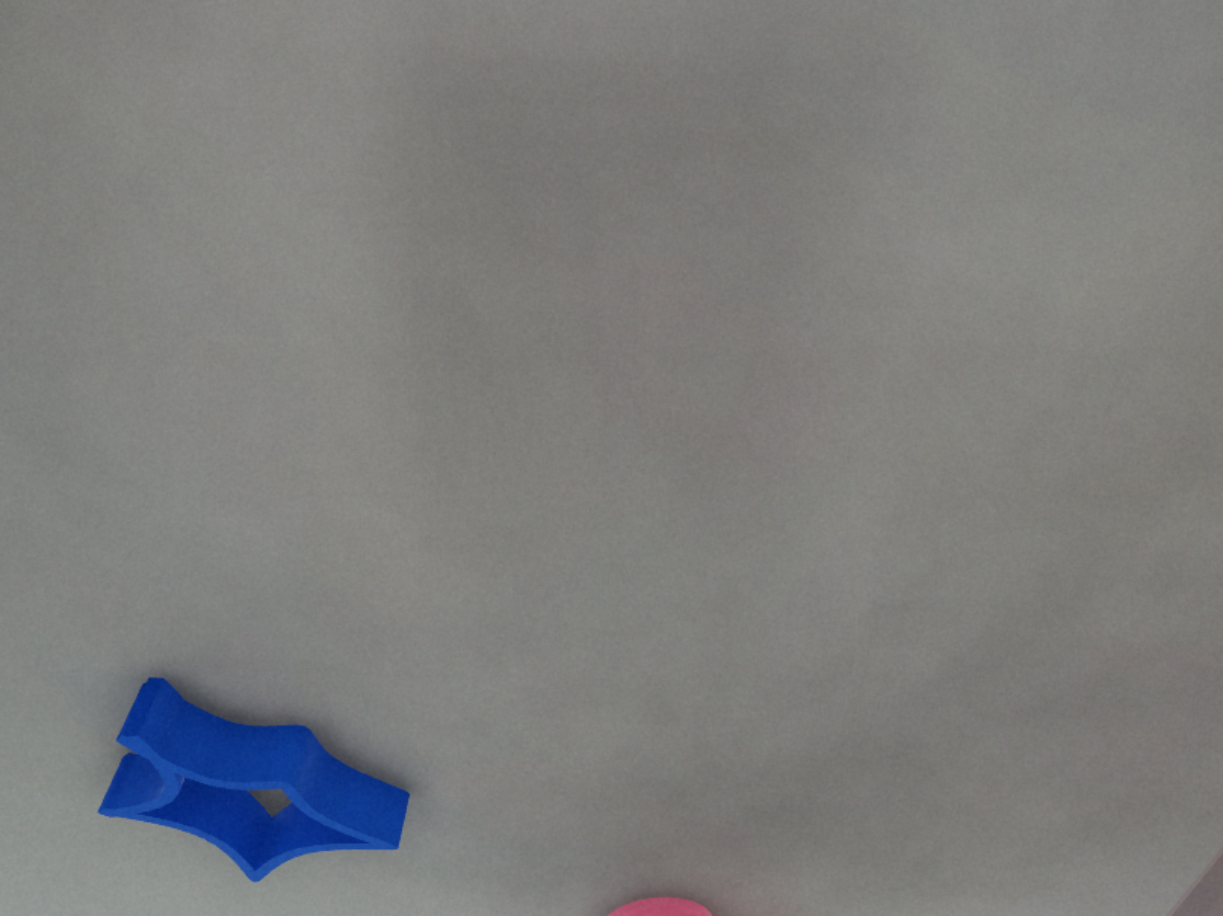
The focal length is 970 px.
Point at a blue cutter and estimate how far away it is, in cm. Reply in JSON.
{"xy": [174, 759], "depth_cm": 14.9}
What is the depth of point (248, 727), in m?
0.159
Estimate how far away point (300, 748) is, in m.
0.157
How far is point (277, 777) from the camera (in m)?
0.152
